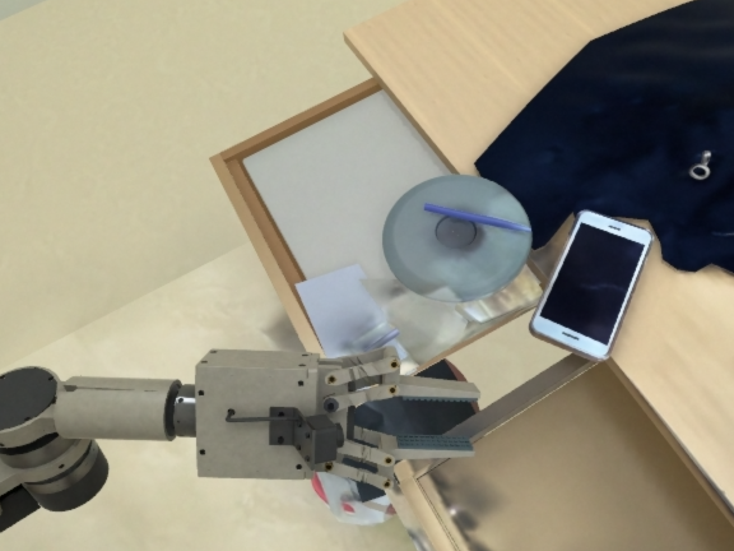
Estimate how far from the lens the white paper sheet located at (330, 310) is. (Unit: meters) 0.571 m
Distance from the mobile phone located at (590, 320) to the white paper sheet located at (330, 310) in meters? 0.282 m
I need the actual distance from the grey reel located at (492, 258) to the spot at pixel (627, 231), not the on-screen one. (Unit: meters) 0.147 m
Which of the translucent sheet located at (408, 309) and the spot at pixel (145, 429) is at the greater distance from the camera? the translucent sheet located at (408, 309)
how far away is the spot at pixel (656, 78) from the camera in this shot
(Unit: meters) 0.602 m
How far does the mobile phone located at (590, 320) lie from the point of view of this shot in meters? 0.494 m
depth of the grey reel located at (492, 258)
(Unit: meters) 0.540 m
